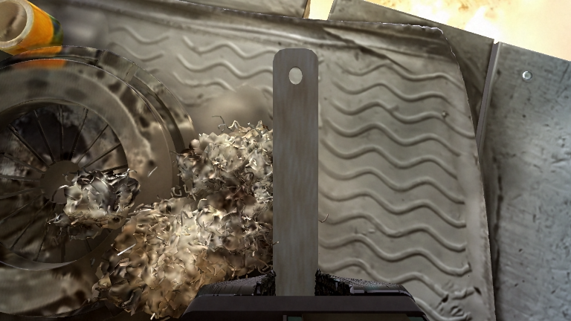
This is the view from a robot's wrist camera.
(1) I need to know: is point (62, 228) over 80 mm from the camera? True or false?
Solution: True
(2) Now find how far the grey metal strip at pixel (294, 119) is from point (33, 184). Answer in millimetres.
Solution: Going straight from point (33, 184) to the grey metal strip at pixel (294, 119) covers 226 mm.
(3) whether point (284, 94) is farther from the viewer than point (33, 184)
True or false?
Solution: False
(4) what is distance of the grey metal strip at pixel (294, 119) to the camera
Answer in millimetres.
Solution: In this image, the depth of the grey metal strip at pixel (294, 119) is roughly 155 mm.
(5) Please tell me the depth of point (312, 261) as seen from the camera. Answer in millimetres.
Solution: The image puts point (312, 261) at a depth of 157 mm.
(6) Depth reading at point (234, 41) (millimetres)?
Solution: The image puts point (234, 41) at a depth of 242 mm.
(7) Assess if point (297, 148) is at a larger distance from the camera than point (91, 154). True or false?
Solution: False
